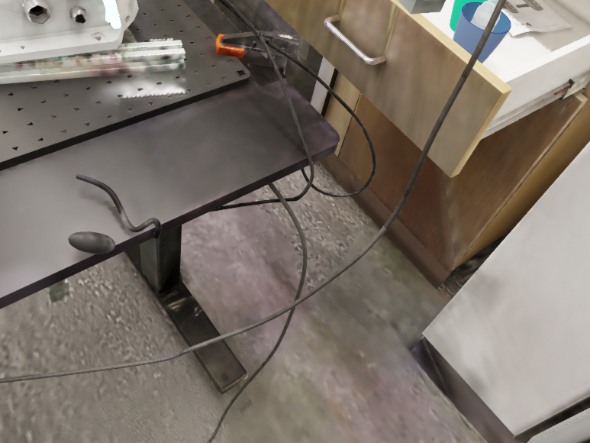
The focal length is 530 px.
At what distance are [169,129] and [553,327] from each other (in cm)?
73.5

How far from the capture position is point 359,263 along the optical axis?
4.807ft

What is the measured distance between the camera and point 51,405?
3.657 ft

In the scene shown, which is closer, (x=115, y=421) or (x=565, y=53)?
(x=565, y=53)

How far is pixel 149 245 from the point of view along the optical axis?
1109mm

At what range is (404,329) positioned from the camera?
136.9 cm

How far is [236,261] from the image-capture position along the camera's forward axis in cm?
139.9

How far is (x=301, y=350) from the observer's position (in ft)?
4.212

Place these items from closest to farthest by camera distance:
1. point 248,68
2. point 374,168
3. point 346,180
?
point 248,68, point 374,168, point 346,180

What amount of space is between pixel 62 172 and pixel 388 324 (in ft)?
3.263

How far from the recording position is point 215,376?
1142 mm

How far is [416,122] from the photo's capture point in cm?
74.4

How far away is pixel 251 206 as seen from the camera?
4.970 feet

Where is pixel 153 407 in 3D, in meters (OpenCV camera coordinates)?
(-0.305, 0.400, 1.147)

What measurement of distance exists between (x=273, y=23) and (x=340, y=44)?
0.747 meters

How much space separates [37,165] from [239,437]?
796 millimetres

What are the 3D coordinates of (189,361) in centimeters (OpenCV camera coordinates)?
(-24.1, 32.1, 122.0)

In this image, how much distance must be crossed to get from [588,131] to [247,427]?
0.973 metres

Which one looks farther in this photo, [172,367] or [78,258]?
[172,367]

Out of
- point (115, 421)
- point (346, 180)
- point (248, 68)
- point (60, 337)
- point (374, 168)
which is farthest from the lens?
point (346, 180)

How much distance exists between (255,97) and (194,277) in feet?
2.495

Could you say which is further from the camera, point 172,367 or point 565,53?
point 172,367

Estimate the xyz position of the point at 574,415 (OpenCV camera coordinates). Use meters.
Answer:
(0.533, 0.371, 1.001)
